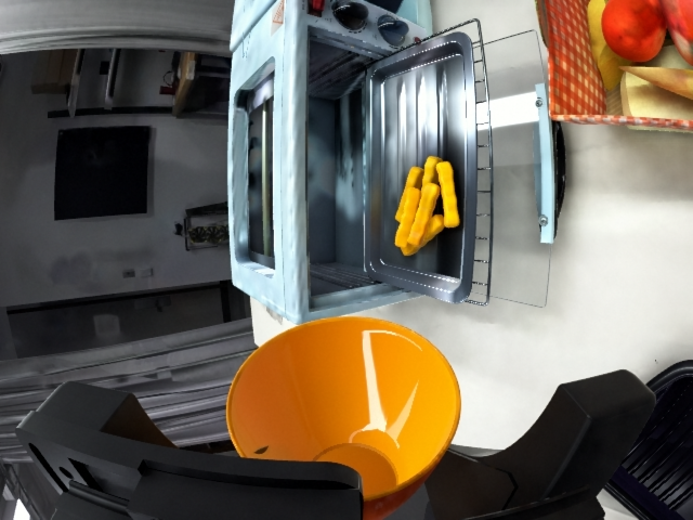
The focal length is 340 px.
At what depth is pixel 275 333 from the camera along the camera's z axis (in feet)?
2.825

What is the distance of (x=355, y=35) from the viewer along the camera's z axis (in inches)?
10.79

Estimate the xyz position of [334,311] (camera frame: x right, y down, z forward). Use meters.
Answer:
(-0.011, 0.046, 0.297)

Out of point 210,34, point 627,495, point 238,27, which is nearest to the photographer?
point 627,495

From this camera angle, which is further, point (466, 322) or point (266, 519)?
point (466, 322)

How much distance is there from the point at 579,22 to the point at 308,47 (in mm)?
236

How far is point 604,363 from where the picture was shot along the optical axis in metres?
0.238

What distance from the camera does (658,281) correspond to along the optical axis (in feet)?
0.639

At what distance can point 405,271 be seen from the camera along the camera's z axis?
31.5 cm

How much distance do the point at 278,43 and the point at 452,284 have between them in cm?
26.4

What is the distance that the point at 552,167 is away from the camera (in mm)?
232

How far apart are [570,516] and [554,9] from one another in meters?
0.279

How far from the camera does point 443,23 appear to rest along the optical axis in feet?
1.111

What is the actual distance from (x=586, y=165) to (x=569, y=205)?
0.135ft

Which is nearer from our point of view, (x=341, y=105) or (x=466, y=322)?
(x=466, y=322)

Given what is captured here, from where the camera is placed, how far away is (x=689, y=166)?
16.1cm

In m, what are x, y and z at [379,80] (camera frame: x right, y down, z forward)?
(0.034, -0.182, 0.310)
